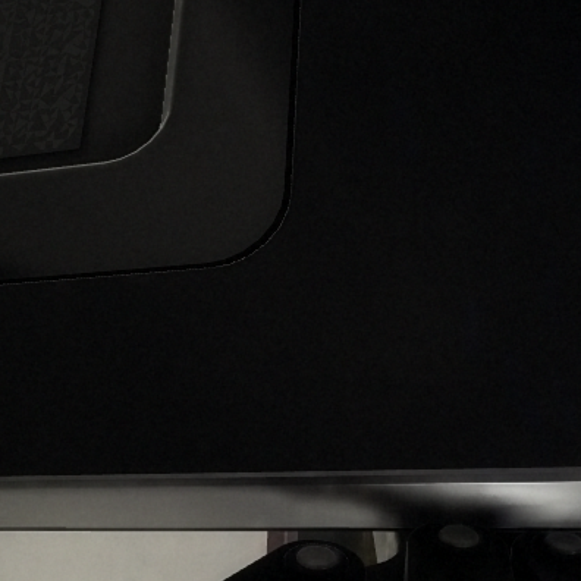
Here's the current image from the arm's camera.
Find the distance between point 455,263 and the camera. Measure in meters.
approx. 0.120 m

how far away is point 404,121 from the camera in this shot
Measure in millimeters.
approx. 131 mm

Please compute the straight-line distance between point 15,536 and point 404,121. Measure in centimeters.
approx. 83.8 cm

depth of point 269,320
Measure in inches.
approx. 4.8 in

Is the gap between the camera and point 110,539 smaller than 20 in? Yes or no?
no

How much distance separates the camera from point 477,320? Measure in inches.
approx. 4.6 in

